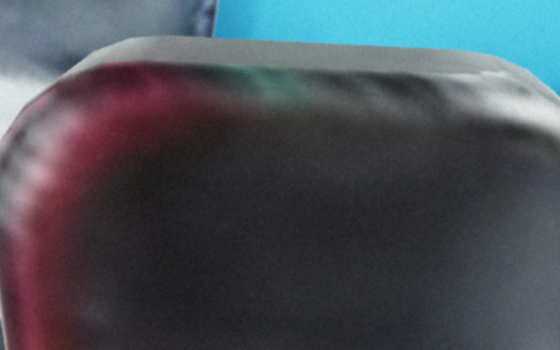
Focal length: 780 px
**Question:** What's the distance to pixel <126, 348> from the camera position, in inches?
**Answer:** Pixel <126, 348> sits about 2.7 inches away.

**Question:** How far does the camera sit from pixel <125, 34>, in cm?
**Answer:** I'd say 10.8 centimeters.

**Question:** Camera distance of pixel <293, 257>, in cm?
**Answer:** 6.5 centimeters or so.

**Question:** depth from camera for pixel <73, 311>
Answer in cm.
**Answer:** I'd say 6.7 centimeters.

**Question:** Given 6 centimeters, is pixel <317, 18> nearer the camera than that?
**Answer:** Nope.

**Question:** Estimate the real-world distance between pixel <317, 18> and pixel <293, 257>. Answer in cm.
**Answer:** Straight line: 7.1 centimeters.

